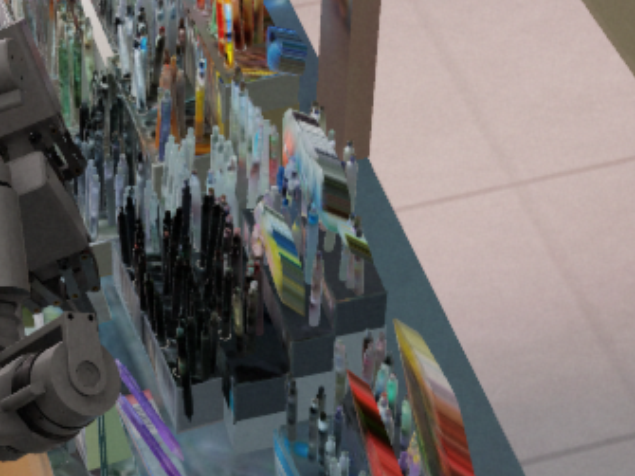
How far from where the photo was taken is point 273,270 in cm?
190.8

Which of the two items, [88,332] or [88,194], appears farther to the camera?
[88,194]

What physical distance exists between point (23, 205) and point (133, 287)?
0.36 m

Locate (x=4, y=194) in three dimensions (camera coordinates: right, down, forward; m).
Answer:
(-0.245, -0.034, 1.557)

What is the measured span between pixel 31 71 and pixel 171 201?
259 mm

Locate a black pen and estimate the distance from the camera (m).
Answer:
[167, 270], 2.030 m

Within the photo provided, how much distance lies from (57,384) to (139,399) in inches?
23.68

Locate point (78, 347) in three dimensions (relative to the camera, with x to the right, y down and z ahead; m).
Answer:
(-0.173, 0.080, 1.441)

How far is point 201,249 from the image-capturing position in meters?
2.01

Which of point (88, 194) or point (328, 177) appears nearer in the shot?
point (328, 177)

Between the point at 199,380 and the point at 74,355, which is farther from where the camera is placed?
the point at 199,380

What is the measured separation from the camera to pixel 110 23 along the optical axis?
87.04 inches

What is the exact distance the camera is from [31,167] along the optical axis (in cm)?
171.2

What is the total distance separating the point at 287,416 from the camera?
194.0 centimetres

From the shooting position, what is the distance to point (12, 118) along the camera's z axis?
185.4cm

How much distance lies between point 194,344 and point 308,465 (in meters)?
0.16

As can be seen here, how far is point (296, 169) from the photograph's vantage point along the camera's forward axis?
192.3 cm

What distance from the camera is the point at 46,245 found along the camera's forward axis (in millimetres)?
1750
